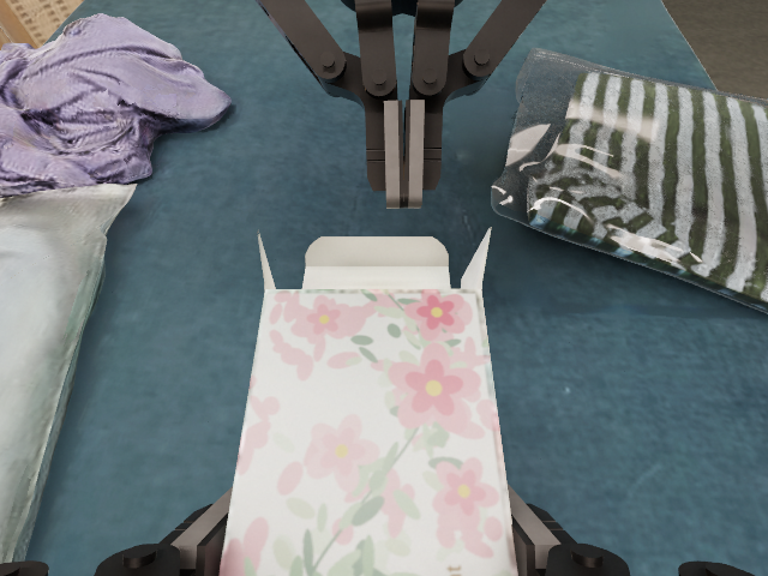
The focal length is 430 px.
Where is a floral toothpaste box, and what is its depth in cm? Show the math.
Location: (369, 403)
Edge pixels: (247, 401), (496, 401)
Span in pixels = 496 - 247 = 249 px
True span ≈ 5.8 cm
Distance from the camera = focal length × true span / span in pixels = 430 × 5.8 / 249 = 10.0 cm
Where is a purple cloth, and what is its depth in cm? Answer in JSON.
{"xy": [48, 120], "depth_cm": 35.7}
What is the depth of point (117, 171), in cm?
34.4
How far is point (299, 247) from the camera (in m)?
0.32
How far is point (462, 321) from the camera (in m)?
0.11
